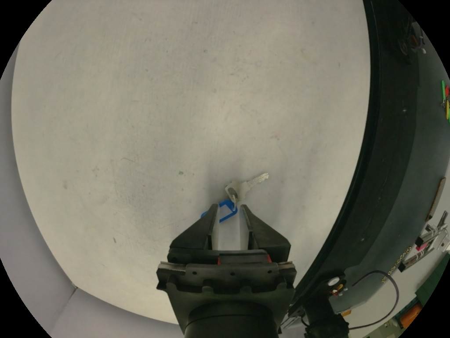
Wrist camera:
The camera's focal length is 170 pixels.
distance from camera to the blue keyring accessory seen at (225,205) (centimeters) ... 18.8
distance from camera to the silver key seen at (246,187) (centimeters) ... 18.1
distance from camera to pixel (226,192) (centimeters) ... 18.7
